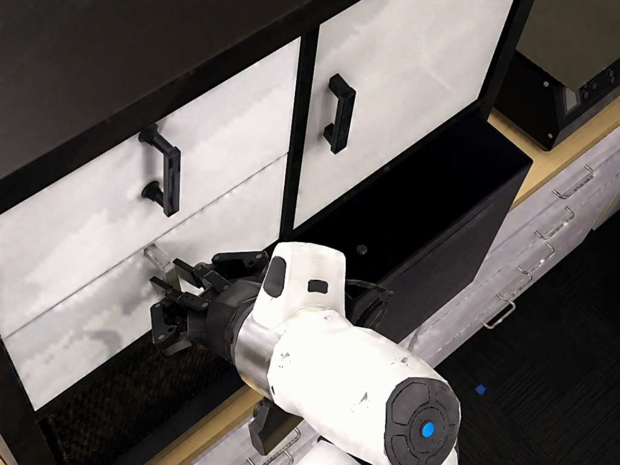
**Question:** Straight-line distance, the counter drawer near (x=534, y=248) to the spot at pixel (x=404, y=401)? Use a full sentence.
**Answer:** The 3D distance between the counter drawer near (x=534, y=248) and the spot at pixel (x=404, y=401) comes to 1.451 m.

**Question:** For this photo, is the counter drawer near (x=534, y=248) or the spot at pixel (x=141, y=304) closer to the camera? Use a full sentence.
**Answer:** Of the counter drawer near (x=534, y=248) and the spot at pixel (x=141, y=304), the shallower in depth is the spot at pixel (x=141, y=304).

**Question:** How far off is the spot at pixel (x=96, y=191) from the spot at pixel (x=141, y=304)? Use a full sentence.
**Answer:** From the spot at pixel (x=141, y=304) to the spot at pixel (x=96, y=191) it is 0.225 m.

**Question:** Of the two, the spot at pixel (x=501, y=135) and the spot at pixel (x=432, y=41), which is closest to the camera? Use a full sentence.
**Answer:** Between the spot at pixel (x=501, y=135) and the spot at pixel (x=432, y=41), the one that comes first in depth is the spot at pixel (x=432, y=41).

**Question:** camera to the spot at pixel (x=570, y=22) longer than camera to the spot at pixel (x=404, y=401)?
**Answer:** yes

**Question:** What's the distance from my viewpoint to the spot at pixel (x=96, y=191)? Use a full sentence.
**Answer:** From the viewpoint of this photo, the spot at pixel (x=96, y=191) is 0.722 m away.

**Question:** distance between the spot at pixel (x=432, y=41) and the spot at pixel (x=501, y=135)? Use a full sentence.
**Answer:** Measured point to point, the spot at pixel (x=432, y=41) and the spot at pixel (x=501, y=135) are 0.278 m apart.

